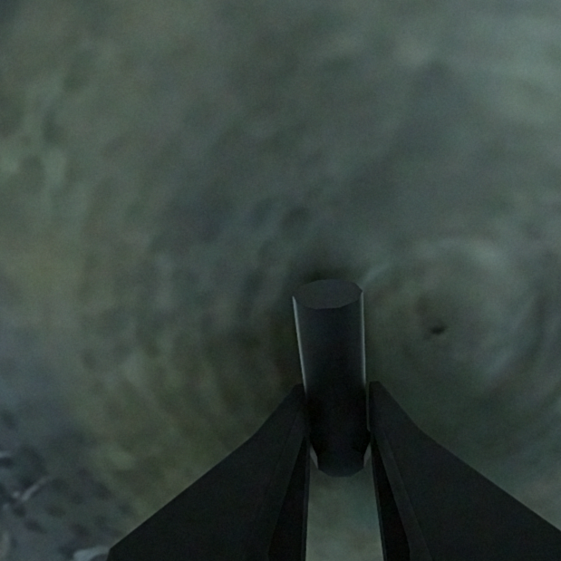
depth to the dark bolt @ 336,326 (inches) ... 3.4
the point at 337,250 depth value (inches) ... 4.1
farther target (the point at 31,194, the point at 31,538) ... point at 31,538
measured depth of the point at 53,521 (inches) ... 4.4
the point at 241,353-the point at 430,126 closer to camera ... point at 430,126
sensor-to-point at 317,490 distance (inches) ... 5.3
